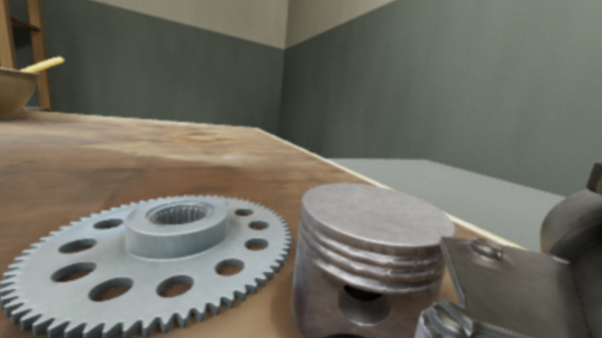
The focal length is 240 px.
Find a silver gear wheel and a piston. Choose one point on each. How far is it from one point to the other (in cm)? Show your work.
Silver gear wheel: pixel (167, 241), depth ≈ 9.6 cm
Piston: pixel (350, 218), depth ≈ 7.2 cm
Difference in the image plane ≈ 7.2 cm
Depth difference = 9.6 − 7.2 = 2.4 cm
Straight-line distance = √(difference in the image plane² + depth difference²) = √(7.2² + 2.4²) = 7.6 cm
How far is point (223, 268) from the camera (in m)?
0.102
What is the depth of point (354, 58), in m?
1.243
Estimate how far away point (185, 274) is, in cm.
9.1
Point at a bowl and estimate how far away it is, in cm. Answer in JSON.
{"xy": [6, 100], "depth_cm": 36.0}
